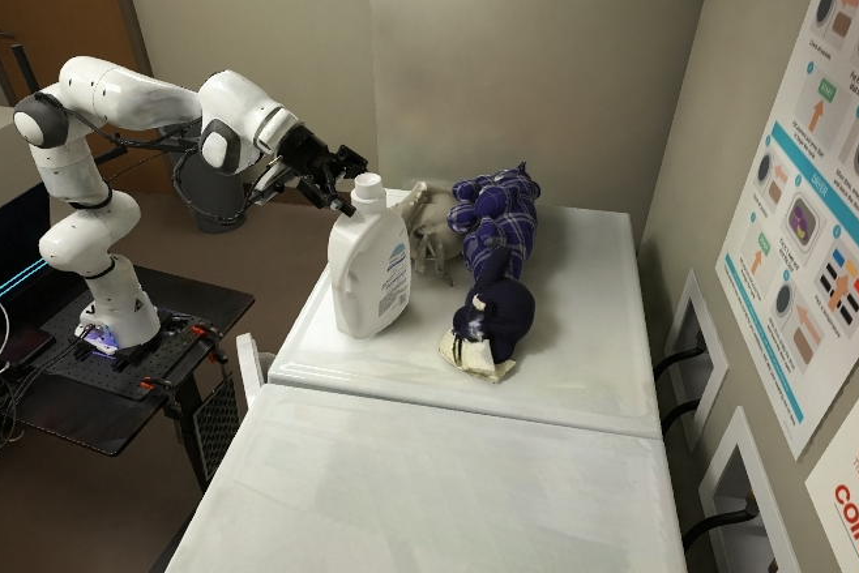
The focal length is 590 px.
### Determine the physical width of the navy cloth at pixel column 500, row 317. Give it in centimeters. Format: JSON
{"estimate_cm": 12.9}

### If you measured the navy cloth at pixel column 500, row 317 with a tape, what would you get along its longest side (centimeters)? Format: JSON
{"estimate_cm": 19.6}

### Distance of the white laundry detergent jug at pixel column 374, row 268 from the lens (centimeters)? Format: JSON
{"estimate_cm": 104.0}

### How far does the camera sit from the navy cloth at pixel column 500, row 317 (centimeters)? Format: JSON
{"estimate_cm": 103.4}

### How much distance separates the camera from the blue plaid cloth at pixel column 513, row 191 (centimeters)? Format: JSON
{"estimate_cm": 125.3}

